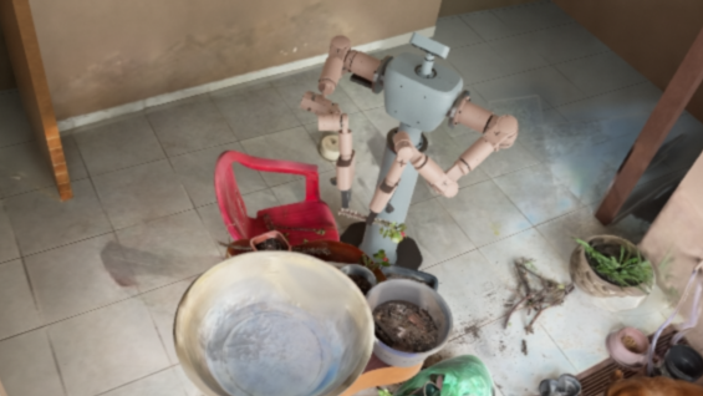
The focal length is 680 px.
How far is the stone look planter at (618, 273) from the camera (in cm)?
345.5
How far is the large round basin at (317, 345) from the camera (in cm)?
204.0
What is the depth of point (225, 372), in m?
2.097
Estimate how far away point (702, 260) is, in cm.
341.2
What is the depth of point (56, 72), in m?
3.544
